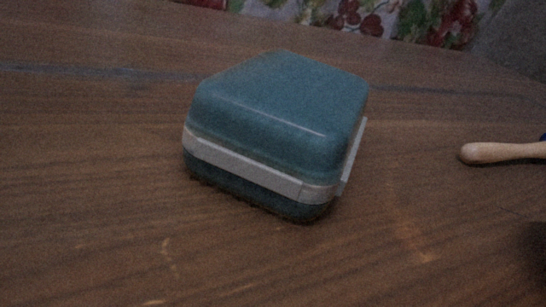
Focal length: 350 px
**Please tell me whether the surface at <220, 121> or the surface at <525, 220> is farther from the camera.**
surface at <525, 220>

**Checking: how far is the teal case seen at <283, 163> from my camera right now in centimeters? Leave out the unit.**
14.8

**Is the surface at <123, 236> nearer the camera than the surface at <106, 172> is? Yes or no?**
yes

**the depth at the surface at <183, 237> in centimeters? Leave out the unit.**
14.1

